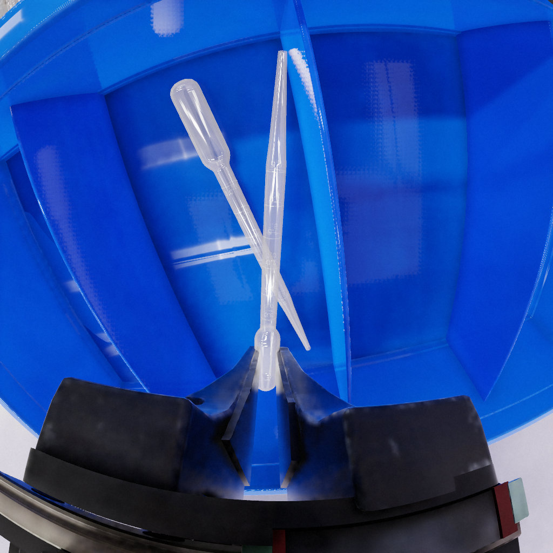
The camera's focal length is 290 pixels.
1. So which is further, the spot at (x=451, y=247) or the spot at (x=417, y=99)?
spot at (x=451, y=247)
2. which of the spot at (x=31, y=453) and the spot at (x=485, y=135) does the camera see from farther away
spot at (x=485, y=135)
3. In this picture, how far from the camera is the clear plastic dropper @ (x=277, y=139)? [centimeters]
8.9
4. Kindly provide the distance between the spot at (x=417, y=99) and the clear plastic dropper @ (x=277, y=139). [centimeters]
7.0
5. distance the spot at (x=89, y=213) and the spot at (x=485, y=135)
[centimeters]
16.4
6. Range to the spot at (x=447, y=106)? [centimeters]
9.9
7. Say how far the spot at (x=31, y=453) is from the spot at (x=316, y=134). [centimeters]
8.3
8. For this image, is the spot at (x=316, y=134) less than 3cm away from the camera? Reply YES or NO.
NO.
